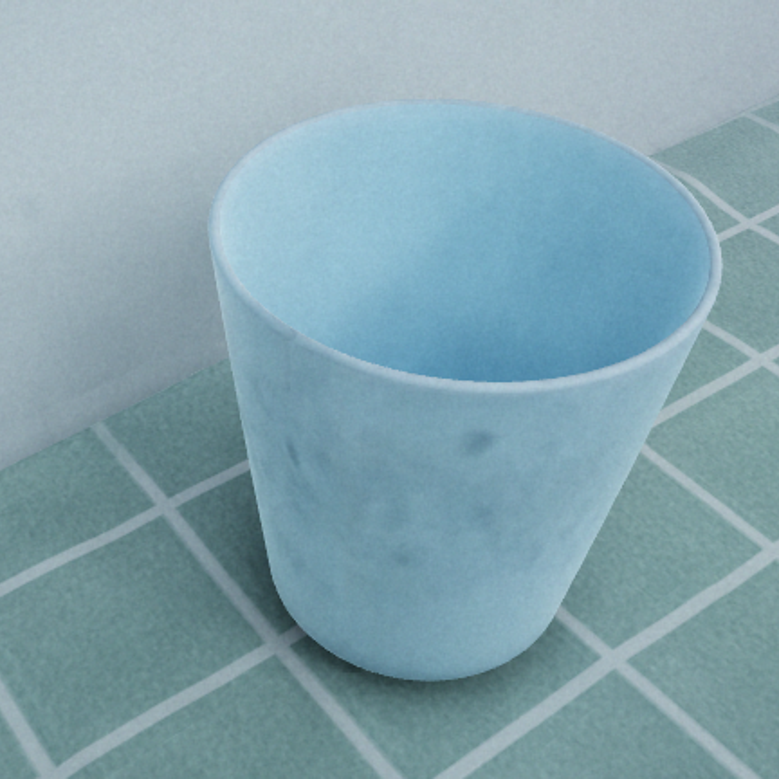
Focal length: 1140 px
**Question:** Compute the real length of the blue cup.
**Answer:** about 96mm

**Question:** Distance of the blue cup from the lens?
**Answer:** about 142mm

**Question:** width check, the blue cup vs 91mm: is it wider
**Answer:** no

